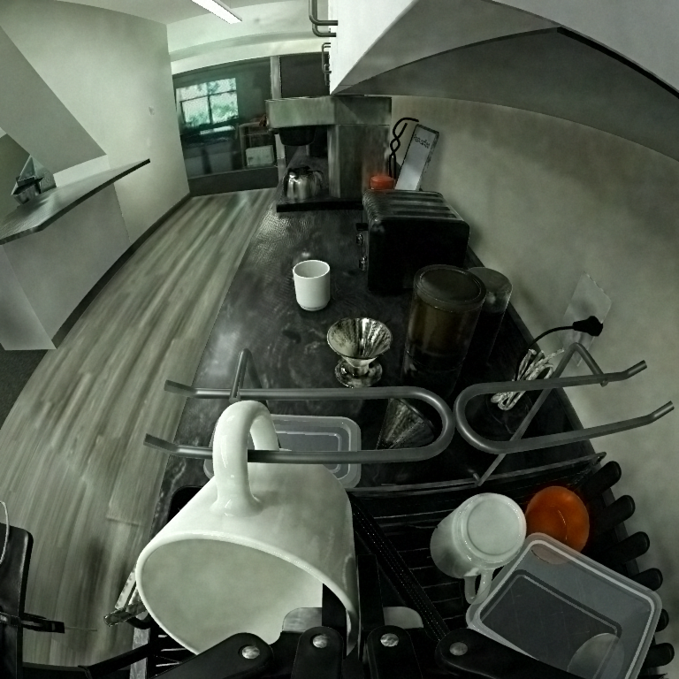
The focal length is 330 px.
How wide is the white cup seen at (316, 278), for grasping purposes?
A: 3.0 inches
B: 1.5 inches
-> A
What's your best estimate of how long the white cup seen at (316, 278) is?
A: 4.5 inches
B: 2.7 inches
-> A
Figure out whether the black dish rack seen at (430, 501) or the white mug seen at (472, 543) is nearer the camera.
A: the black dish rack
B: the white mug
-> B
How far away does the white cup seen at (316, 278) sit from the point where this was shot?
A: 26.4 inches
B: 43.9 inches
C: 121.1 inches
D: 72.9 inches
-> A
